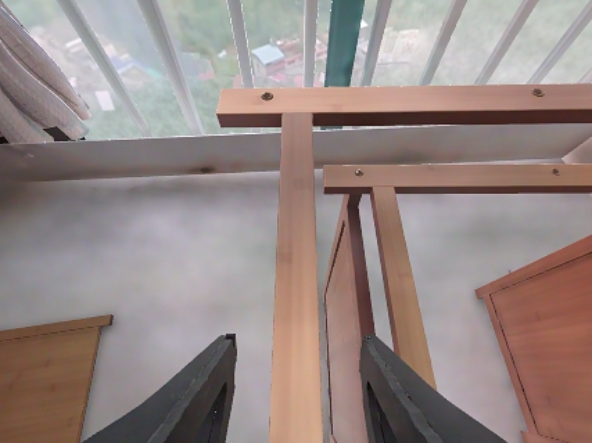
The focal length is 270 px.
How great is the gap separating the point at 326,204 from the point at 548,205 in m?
0.484

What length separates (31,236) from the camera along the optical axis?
569 millimetres

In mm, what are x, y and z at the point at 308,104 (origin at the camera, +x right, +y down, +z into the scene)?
(7, -62, 143)

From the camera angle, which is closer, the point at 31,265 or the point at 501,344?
the point at 501,344

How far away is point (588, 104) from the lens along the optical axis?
14.0cm

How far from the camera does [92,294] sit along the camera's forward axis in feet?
1.663

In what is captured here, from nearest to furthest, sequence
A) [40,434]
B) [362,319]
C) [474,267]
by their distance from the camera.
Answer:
[362,319] < [40,434] < [474,267]

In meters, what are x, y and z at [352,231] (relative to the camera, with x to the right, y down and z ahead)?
(0.044, 0.008, 0.209)

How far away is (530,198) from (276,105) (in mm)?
702

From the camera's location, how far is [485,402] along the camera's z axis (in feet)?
1.373

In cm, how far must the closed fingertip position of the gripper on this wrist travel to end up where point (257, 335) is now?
41.2

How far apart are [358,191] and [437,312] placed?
15.66 inches

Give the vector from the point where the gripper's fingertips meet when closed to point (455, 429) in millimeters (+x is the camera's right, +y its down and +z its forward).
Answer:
(27, -8, -46)

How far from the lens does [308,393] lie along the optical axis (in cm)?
8.2

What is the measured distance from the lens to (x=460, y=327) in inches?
18.58

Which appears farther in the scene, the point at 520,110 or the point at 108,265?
the point at 108,265

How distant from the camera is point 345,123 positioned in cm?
14.6

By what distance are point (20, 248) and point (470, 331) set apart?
2.904 ft

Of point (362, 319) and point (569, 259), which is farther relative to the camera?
point (569, 259)

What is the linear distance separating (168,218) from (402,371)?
0.604m

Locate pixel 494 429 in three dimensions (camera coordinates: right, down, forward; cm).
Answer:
(29.4, 30.9, 40.2)

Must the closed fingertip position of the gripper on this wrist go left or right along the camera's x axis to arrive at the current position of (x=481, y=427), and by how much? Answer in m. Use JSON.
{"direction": "right", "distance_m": 0.032}

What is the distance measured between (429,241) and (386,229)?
43.3 cm

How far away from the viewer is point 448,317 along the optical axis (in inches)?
18.90

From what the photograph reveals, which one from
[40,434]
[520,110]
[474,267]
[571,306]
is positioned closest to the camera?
[520,110]

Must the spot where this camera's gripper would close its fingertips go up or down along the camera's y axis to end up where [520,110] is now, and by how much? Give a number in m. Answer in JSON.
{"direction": "up", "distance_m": 0.101}

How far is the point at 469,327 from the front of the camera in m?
0.472
